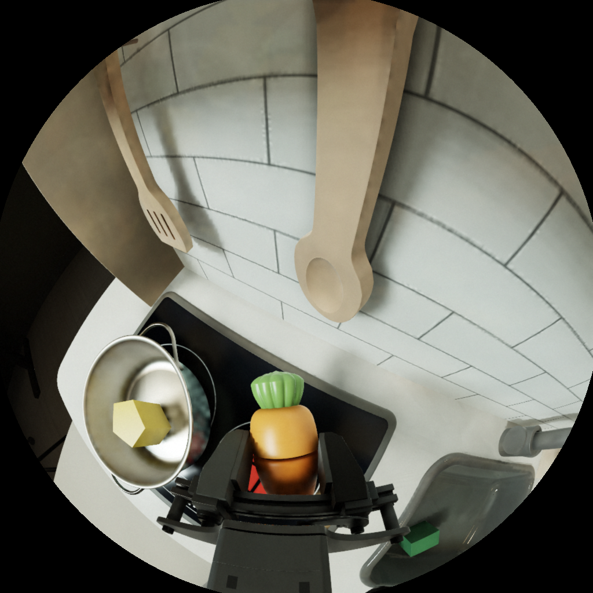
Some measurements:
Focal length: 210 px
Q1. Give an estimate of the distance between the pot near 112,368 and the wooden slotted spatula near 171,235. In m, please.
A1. 0.140 m

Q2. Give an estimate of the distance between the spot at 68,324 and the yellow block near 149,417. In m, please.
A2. 1.474 m

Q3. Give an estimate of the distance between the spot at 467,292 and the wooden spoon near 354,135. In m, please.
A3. 0.077 m

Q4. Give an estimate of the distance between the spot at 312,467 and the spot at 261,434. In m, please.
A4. 0.033 m

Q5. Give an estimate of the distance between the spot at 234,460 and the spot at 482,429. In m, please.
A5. 0.247 m

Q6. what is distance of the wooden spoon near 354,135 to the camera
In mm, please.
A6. 33 mm

